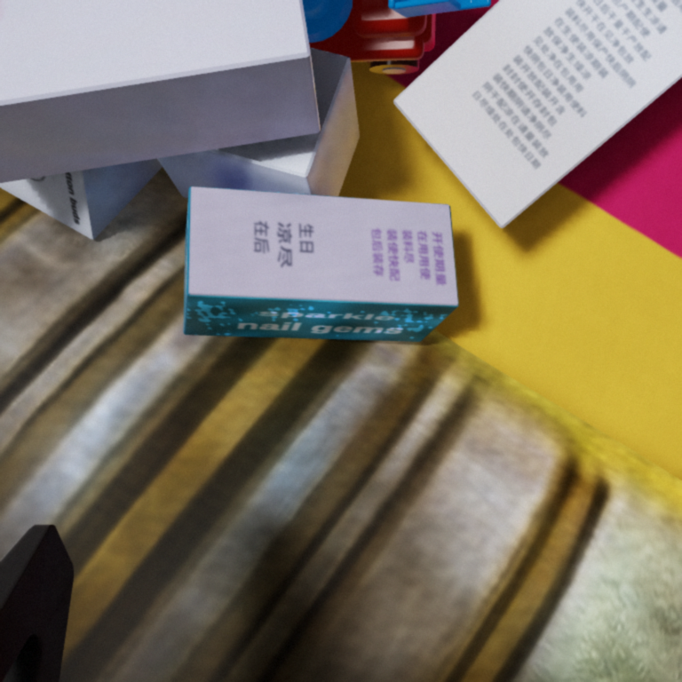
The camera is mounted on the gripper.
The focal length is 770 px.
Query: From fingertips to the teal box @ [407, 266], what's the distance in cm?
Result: 8.8 cm
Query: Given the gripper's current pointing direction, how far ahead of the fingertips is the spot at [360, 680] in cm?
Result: 1.1 cm
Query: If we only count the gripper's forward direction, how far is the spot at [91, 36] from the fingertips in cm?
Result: 7.7 cm
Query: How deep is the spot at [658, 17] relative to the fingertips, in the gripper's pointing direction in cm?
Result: 11.0 cm
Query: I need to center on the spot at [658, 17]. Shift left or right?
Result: Right
